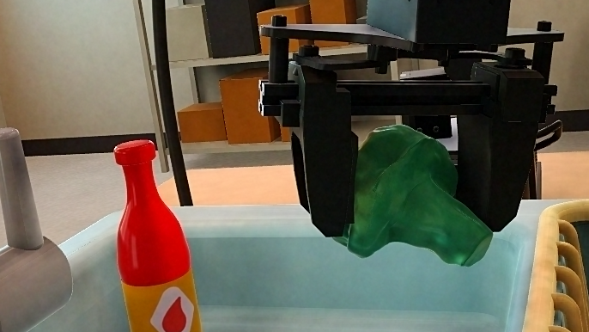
Distance of the green broccoli toy at x=398, y=170 from the lens?
[A] 5.2 in
[B] 7.4 in
[C] 10.4 in
[D] 14.8 in
C
What is the true 3D distance from the gray faucet handle at x=24, y=273 to the green broccoli toy at x=398, y=170?
[A] 2.3 in
[B] 1.1 in
[C] 4.8 in
C
From this vantage point, how far off is the gray faucet handle at x=24, y=273?
[A] 13.0 in
[B] 26.9 in
[C] 9.0 in
[D] 18.7 in
C
What depth would a depth sensor at the camera report for the point at x=142, y=195?
[A] 14.0 in
[B] 4.9 in
[C] 8.3 in
A
Does the point at x=329, y=228 or the point at x=453, y=11 sit farther from the camera?
[A] the point at x=453, y=11
[B] the point at x=329, y=228
B
